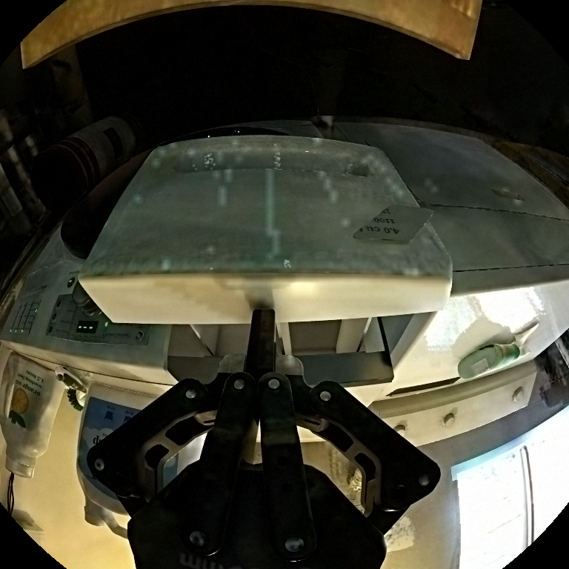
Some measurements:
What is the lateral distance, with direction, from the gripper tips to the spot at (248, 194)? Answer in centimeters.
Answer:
Left: 1.1 cm.
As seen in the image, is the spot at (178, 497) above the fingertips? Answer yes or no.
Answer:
No.
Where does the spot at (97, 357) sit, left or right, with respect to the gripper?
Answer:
Left.
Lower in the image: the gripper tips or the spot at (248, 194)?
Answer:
The gripper tips.
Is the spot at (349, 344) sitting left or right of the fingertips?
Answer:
Right.
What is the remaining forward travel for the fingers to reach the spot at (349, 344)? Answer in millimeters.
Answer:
About 98 mm.
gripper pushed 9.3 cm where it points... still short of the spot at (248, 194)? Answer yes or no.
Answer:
No.
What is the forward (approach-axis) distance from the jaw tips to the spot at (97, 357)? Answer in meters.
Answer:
About 0.023 m.
